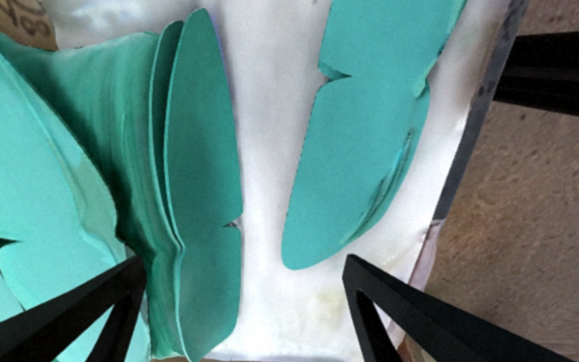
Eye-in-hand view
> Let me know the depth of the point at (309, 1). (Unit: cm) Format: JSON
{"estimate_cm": 14.9}
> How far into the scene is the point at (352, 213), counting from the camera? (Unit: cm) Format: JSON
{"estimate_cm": 19.2}
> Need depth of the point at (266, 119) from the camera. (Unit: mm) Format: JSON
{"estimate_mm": 170}
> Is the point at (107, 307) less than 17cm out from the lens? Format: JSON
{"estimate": true}
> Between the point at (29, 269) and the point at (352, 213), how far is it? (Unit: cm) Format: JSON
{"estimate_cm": 20.2}
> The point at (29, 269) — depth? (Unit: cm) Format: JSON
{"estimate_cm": 12.8}
